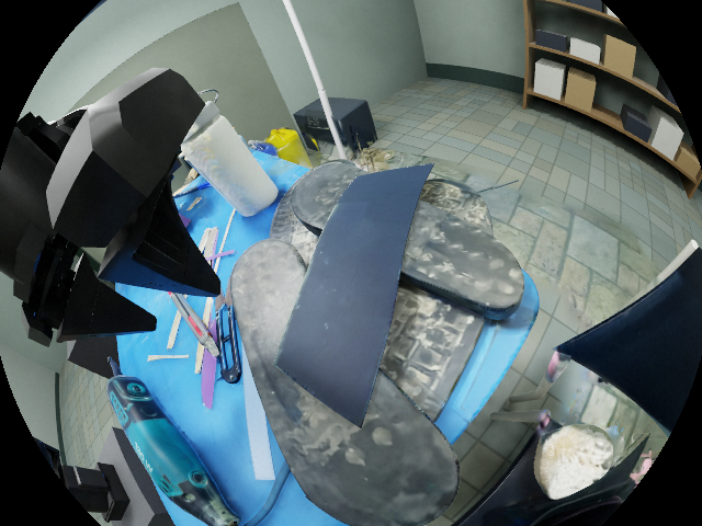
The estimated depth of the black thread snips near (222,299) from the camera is 23.5 centimeters.
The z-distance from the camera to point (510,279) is 14.8 centimeters.
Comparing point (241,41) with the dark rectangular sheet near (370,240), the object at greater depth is point (241,41).
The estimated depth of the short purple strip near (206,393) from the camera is 17.8 centimeters.
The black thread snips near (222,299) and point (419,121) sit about 153.4 centimeters from each other.
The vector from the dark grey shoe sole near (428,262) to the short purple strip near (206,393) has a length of 22.0 centimeters.
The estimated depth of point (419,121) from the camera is 133.3 centimeters.
